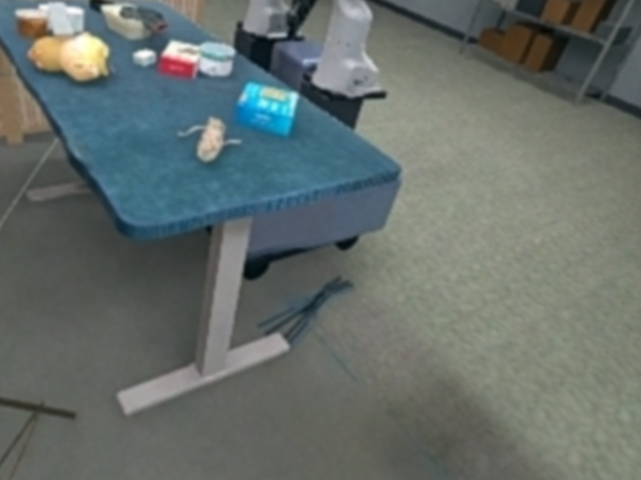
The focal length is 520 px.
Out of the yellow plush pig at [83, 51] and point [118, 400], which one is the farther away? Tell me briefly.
Point [118, 400] is further away.
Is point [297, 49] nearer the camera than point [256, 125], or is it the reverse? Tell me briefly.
I'd say point [256, 125].
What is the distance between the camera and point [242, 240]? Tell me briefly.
Somewhere near 1.26 m.
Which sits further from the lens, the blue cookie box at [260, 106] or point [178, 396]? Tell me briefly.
The farther one is point [178, 396].
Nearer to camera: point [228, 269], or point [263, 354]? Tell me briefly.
Looks like point [228, 269].
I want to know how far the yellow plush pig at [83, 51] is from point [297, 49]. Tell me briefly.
Approximately 0.77 m.
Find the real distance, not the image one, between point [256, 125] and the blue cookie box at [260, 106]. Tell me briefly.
It's about 0.05 m.
